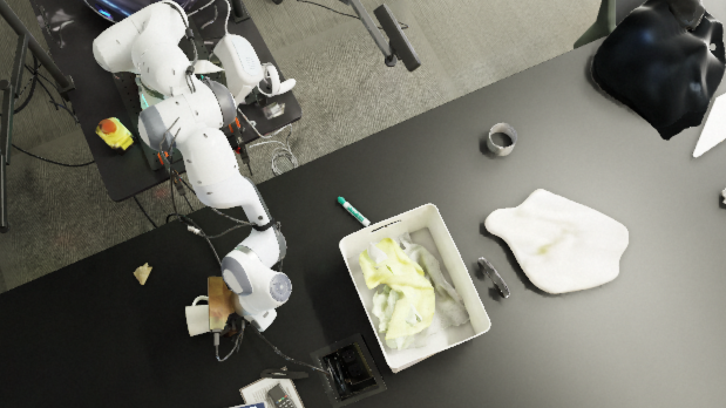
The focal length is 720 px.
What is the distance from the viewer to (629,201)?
2161 mm

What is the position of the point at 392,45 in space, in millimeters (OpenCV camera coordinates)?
(69, -376, 1698)

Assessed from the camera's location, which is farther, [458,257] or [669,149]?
[669,149]

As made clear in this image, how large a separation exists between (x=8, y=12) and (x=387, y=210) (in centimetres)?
115.1

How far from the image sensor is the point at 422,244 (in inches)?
83.05

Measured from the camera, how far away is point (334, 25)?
3.22 meters

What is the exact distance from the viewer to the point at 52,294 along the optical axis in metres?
2.06

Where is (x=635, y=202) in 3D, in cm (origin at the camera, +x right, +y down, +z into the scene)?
(81.8, -0.5, 216.0)

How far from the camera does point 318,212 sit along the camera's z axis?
2.15m

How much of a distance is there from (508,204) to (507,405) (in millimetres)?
583

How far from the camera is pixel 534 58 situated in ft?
10.38

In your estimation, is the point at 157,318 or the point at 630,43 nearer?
the point at 157,318

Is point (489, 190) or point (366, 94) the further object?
point (366, 94)

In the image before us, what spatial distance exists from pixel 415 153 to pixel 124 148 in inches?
34.54

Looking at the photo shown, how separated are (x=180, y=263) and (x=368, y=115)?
4.100 feet

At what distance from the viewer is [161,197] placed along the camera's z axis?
9.636 ft

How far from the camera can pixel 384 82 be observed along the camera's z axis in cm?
311.8
